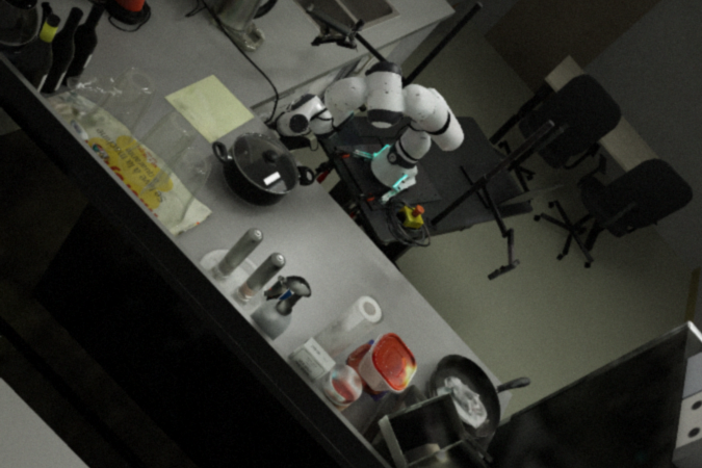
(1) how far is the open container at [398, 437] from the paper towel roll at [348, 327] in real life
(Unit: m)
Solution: They're about 0.34 m apart.
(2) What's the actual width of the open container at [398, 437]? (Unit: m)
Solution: Maybe 0.17 m.
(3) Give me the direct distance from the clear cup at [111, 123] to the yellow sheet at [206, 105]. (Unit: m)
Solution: ~0.47 m
